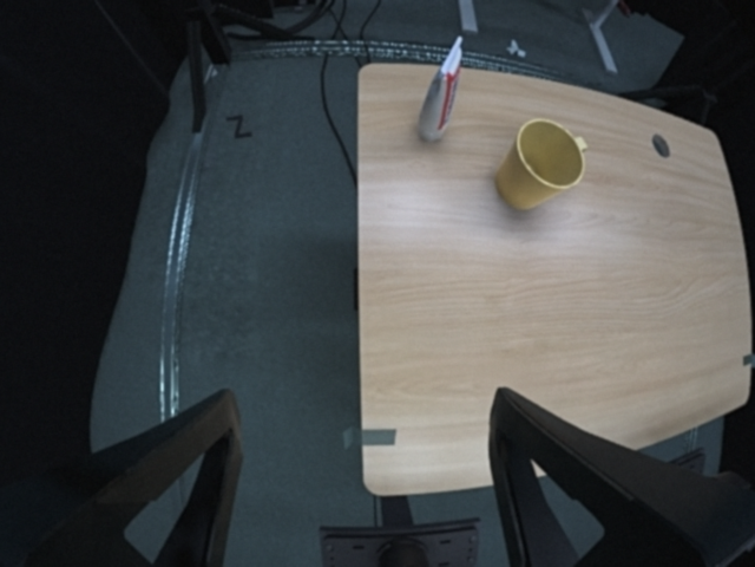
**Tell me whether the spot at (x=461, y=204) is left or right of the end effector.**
right

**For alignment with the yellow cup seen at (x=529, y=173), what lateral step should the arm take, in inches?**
right 6.9 inches

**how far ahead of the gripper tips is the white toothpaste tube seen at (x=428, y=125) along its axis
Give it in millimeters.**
369 millimeters

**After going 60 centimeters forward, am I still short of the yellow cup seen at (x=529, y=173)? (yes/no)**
no

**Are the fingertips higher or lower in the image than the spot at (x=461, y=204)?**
lower

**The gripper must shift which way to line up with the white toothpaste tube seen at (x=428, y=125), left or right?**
right

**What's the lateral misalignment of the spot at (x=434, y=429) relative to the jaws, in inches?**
right 3.2 inches

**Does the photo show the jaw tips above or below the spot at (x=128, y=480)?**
above

